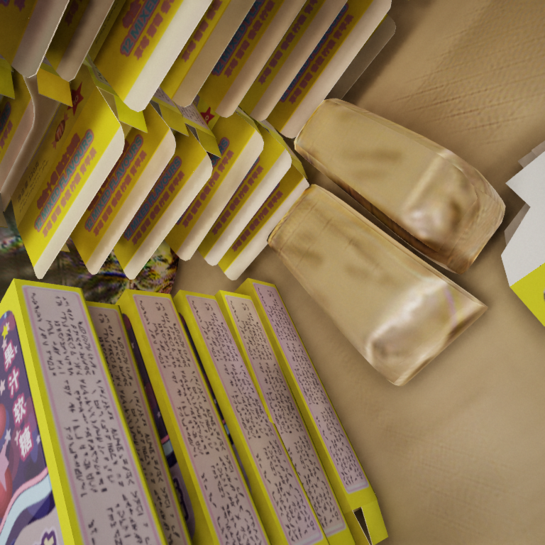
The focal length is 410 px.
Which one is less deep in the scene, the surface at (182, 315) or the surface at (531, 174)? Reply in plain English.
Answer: Should be the surface at (531, 174).
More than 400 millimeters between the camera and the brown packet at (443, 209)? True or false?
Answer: false
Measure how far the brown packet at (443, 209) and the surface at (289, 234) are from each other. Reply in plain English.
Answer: I'd say 110 millimeters.
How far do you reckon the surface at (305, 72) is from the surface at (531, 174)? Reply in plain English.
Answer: roughly 145 millimeters
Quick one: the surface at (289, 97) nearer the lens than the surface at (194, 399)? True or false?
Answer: false
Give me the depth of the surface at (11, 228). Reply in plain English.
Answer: The depth is 282 millimeters.
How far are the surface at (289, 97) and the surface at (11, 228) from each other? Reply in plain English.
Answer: Roughly 208 millimeters in a straight line.
